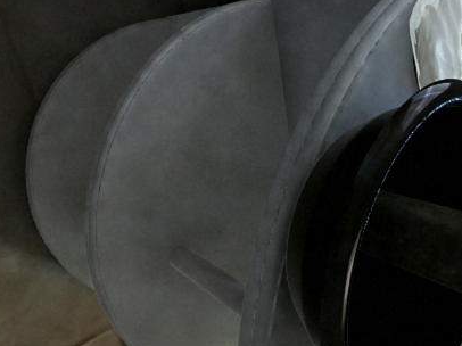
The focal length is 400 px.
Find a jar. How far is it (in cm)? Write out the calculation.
Location: (406, 221)
Edge pixels: (423, 277), (443, 206)
Size in pixels = √((443 − 423)² + (277 − 206)²) = 74 px
True size ≈ 3.9 cm
Depth = focal length × true size / size in pixels = 400 × 3.9 / 74 = 21.1 cm
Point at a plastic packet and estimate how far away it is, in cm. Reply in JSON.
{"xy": [440, 40], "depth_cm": 25.3}
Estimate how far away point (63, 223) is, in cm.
64.0
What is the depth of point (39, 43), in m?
0.642
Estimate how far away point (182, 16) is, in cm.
67.0
